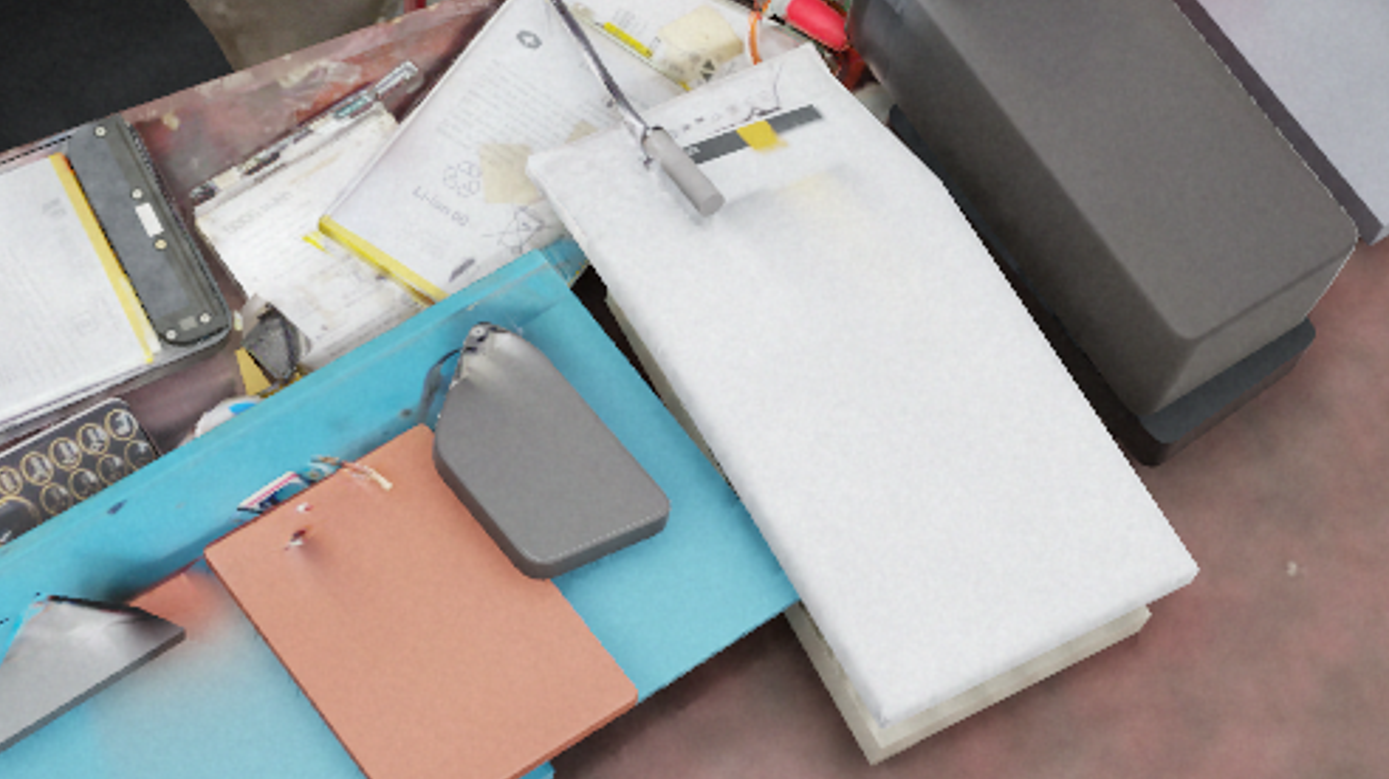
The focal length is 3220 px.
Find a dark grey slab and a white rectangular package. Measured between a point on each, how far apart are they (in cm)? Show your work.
Dark grey slab: pixel (518, 444), depth ≈ 80.9 cm
White rectangular package: pixel (820, 244), depth ≈ 84.0 cm
Difference in the image plane ≈ 9.2 cm
Depth difference = 84.0 − 80.9 = 3.1 cm
Distance = √(difference in the image plane² + depth difference²) = √(9.2² + 3.1²) = 9.7 cm
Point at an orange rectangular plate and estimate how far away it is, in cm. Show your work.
Pixel: (498, 653)
Edges: (310, 702), (505, 556)
Apparent span = √((505 − 310)² + (702 − 556)²) = 244 px
Real span ≈ 6.1 cm
Distance from the camera = focal length × real span / apparent span = 3220 × 6.1 / 244 = 80.5 cm
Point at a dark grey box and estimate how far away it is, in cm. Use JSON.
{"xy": [1187, 238], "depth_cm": 83.8}
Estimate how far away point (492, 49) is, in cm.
88.6
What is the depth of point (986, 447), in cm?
82.1
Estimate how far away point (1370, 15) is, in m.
0.933
